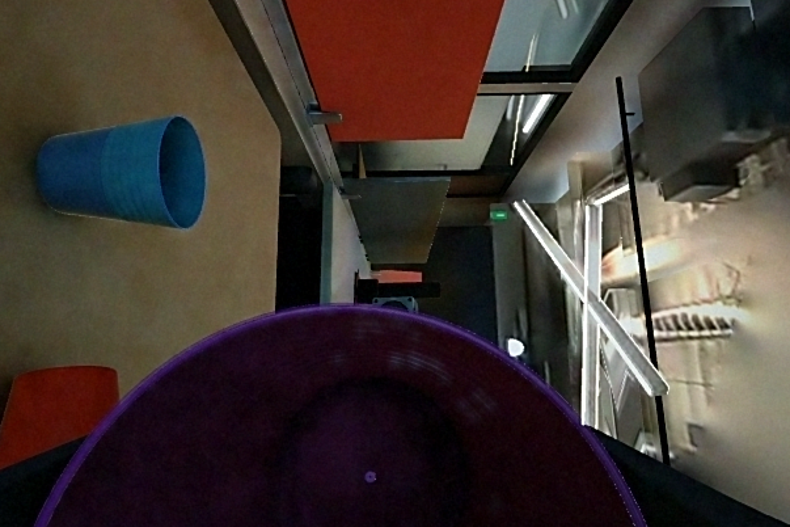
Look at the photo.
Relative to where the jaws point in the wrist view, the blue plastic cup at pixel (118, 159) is 2.2 cm up.
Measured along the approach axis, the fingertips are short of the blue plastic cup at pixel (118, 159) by 23.0 cm.
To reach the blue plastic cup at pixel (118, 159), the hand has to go left.
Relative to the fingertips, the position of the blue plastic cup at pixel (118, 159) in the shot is higher.
